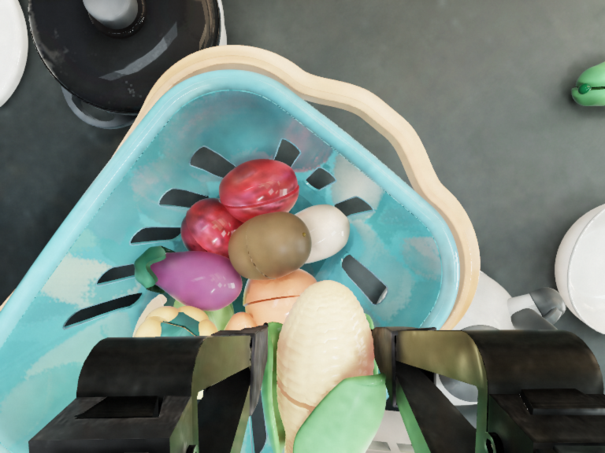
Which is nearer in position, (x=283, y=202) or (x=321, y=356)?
(x=321, y=356)

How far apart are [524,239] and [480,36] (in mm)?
177

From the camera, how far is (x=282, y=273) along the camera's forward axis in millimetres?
230

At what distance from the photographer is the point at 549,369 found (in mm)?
59

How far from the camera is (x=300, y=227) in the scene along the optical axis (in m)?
0.225

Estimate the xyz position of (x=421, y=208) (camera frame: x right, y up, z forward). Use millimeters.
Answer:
(58, 9, 169)

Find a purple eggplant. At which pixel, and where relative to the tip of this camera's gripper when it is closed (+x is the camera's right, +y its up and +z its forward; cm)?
[165,267], offset (-9.9, 1.6, 10.0)

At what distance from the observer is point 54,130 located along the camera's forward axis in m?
0.281

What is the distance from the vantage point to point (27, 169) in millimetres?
284

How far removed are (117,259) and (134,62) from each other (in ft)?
0.393

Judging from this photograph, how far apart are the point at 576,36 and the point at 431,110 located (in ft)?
0.444

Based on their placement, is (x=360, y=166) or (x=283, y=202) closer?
(x=360, y=166)

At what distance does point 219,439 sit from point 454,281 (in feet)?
0.432

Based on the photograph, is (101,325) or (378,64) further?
(378,64)

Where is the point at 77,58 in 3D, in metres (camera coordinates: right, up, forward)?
(-0.133, 0.100, 0.207)

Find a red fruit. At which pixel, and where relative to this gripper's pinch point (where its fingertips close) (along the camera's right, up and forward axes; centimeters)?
[262,195], offset (-3.3, 6.5, 10.1)

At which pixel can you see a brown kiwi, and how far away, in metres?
(263, 255), 0.220 metres

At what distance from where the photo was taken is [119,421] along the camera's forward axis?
2.03 inches

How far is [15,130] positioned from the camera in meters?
0.280

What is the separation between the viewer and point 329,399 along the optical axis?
0.378ft
